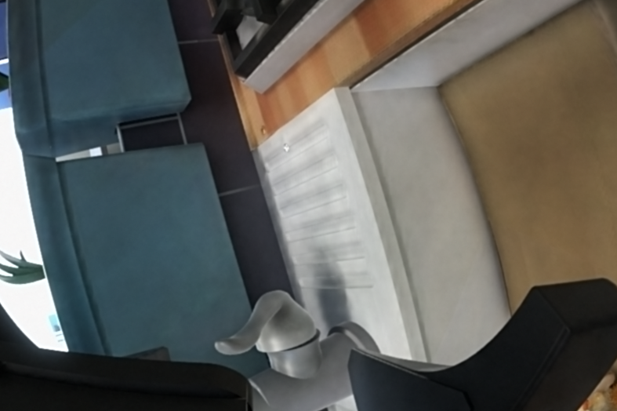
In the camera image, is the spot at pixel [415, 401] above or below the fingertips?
below
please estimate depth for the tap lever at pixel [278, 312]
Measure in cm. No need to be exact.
22
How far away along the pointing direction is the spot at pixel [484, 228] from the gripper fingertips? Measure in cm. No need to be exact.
11
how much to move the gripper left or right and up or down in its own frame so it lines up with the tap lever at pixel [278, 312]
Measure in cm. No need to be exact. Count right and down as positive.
(1, 3)
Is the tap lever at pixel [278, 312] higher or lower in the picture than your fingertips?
higher
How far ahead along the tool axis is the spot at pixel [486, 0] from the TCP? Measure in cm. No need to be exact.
5
